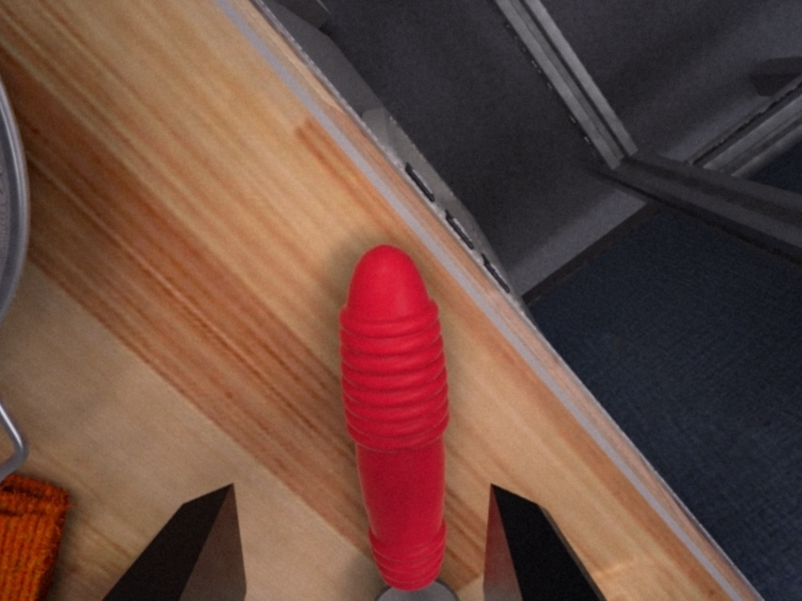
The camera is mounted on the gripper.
- how much do i slide the jaws over and up or down so they're lined up on the spoon seen at (400, 346)
Round it.
- 1 centimeter right, then 3 centimeters up
- fingers to the surface at (100, 212) how far
Round it.
- around 9 centimeters
- What side-to-side motion aligns the claw with the surface at (467, 339)? Round it.
- 2 centimeters right
- Which way is the surface at (155, 339), left or right of the gripper jaws?
- left
- Along the approach direction, how far is the spoon seen at (400, 346) past the fingertips? Round it.
- around 2 centimeters
- How far ahead of the fingertips is the surface at (467, 339), measured along the gripper's pointing direction? Round it.
- around 4 centimeters
